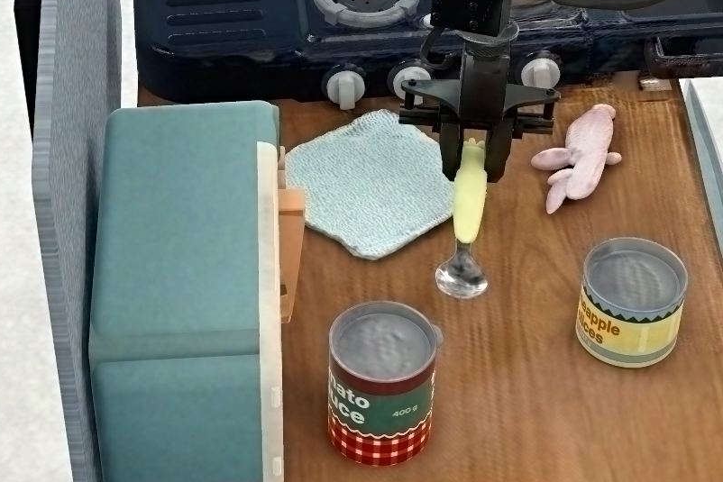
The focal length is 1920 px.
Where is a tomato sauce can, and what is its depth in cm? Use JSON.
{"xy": [389, 337], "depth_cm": 116.1}
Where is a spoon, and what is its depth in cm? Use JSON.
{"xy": [468, 284], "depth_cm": 123.4}
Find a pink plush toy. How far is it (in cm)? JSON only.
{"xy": [593, 138], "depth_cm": 135.1}
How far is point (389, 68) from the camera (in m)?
1.41
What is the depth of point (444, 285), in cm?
122.8
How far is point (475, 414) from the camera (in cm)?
121.3
